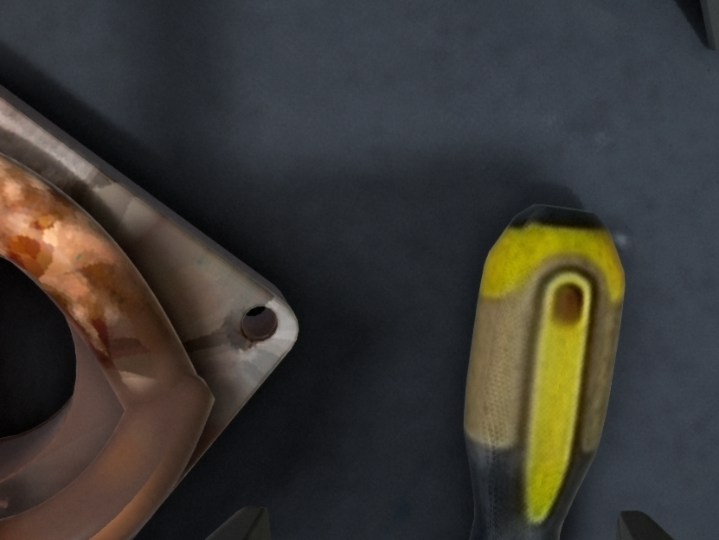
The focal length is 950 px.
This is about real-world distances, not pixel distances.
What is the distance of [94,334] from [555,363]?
0.079 metres

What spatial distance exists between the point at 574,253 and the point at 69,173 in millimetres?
86

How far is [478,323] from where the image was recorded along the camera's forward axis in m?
0.180

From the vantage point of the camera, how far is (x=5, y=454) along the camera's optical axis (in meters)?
0.168

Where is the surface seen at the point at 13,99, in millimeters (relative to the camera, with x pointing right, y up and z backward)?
(-56, 28, -158)

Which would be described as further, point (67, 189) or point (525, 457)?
point (525, 457)

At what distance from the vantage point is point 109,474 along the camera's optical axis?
0.139m

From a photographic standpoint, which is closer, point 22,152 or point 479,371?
point 22,152

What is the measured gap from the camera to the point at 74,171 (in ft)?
0.489

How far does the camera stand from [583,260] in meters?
0.169

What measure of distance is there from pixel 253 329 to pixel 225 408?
0.017m

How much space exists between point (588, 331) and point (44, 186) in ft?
0.309

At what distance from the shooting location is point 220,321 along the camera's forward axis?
155mm

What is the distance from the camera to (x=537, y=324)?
16.9 centimetres

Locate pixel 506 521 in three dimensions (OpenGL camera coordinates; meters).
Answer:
(0.028, -0.047, -0.179)

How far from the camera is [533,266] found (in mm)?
169

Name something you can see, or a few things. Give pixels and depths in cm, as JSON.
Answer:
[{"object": "yellow black screwdriver", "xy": [537, 411], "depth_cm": 17.1}]

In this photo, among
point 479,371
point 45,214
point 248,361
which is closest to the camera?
point 45,214
